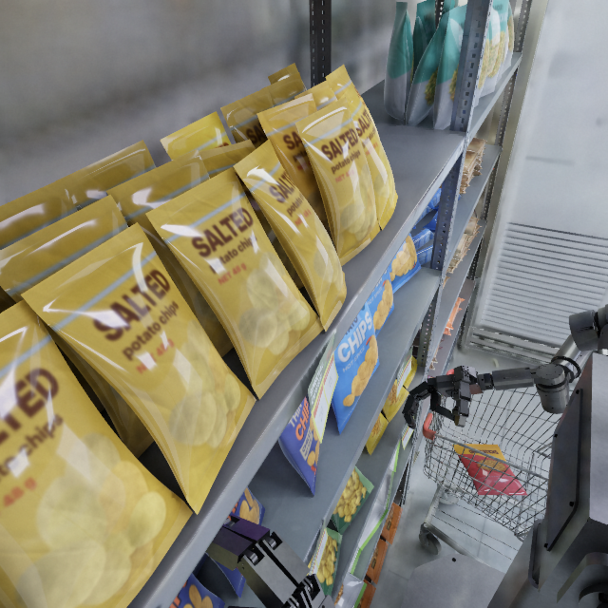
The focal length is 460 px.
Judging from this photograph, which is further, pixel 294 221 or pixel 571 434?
pixel 571 434

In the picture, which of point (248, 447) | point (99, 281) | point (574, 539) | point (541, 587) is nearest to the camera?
point (99, 281)

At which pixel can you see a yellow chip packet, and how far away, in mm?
[232, 276], 413 mm

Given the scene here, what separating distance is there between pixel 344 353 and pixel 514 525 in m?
1.65

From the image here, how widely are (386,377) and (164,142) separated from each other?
2.134 ft

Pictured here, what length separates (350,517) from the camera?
109.1 cm

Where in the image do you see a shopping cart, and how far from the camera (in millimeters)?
(445, 493), 1967 millimeters

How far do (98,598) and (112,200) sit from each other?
29.3cm

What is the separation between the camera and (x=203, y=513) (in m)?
0.35

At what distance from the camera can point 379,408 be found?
2.972 ft

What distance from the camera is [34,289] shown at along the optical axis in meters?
0.28

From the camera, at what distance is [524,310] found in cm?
248.9

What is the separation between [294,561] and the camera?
47.2 centimetres

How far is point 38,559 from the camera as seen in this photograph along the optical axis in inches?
9.64

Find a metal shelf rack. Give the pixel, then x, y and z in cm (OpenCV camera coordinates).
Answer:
[471, 69], at (35.7, -49.8, 97.0)

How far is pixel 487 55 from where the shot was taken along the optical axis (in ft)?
3.76

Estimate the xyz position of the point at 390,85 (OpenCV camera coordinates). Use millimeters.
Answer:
(213, -536, 1116)

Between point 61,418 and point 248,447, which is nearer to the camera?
point 61,418

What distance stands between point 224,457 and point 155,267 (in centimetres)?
16.7

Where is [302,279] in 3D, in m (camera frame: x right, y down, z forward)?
(-0.002, -0.026, 0.496)
